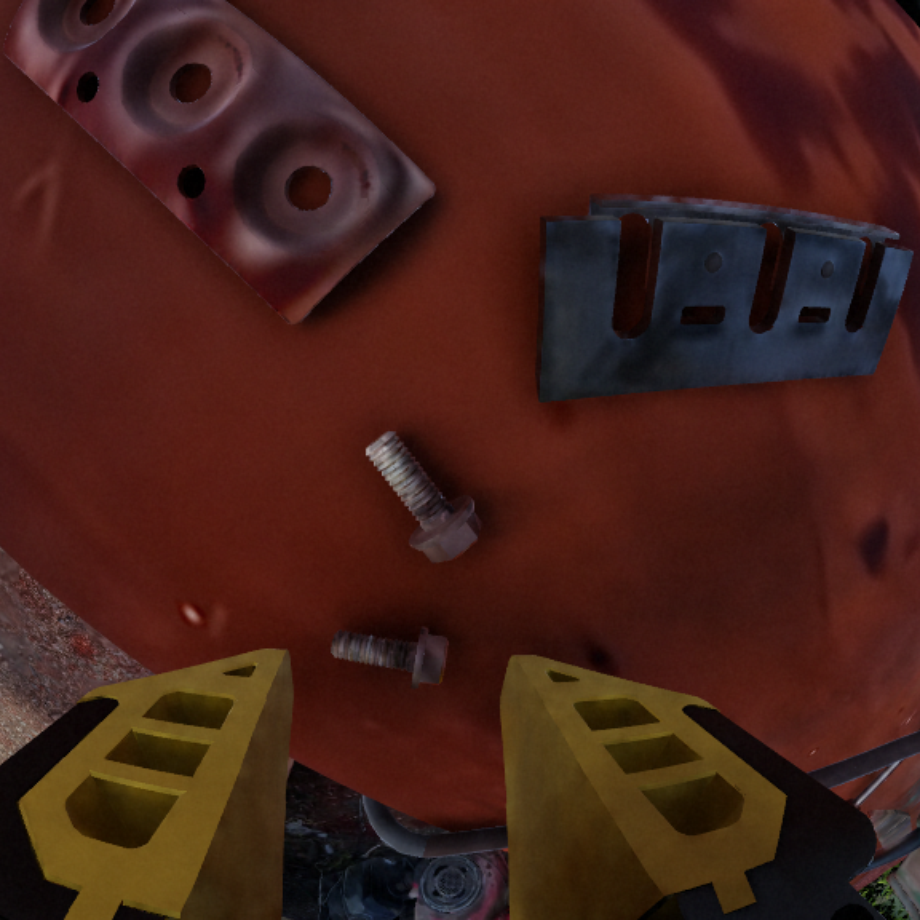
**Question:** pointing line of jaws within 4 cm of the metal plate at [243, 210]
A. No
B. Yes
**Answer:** A.

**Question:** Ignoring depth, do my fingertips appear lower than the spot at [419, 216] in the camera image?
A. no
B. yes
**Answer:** B.

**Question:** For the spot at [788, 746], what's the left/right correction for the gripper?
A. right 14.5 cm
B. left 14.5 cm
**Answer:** A.

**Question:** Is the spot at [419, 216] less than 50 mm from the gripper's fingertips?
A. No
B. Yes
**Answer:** A.

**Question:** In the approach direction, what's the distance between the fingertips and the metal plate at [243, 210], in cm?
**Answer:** 0.6 cm

